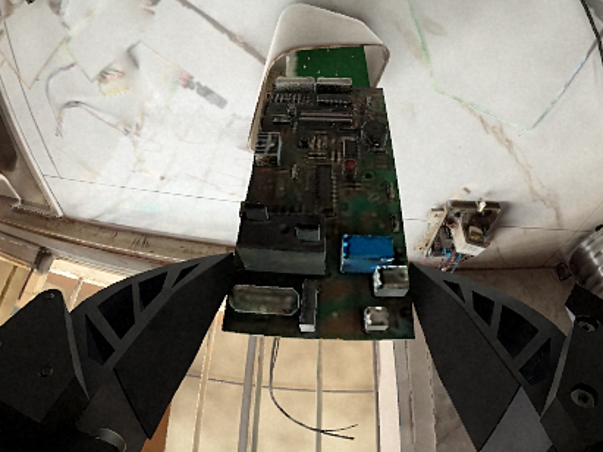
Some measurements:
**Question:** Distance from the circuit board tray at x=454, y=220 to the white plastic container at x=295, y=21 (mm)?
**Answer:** About 337mm

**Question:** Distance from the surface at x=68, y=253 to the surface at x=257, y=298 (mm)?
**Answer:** About 586mm

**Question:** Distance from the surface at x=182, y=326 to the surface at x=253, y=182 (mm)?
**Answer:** About 76mm

